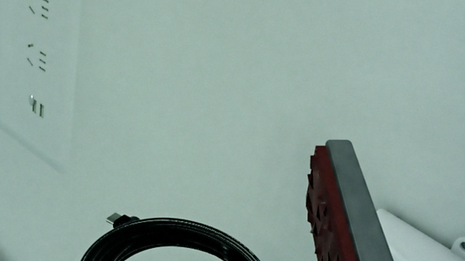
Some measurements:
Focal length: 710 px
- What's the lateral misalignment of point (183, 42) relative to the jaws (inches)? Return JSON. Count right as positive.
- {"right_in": 0.9}
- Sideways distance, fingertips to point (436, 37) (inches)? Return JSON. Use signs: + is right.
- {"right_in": 5.2}
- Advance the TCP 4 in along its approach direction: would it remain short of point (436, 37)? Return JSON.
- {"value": true}
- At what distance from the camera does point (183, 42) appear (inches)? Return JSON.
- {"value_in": 16.8}
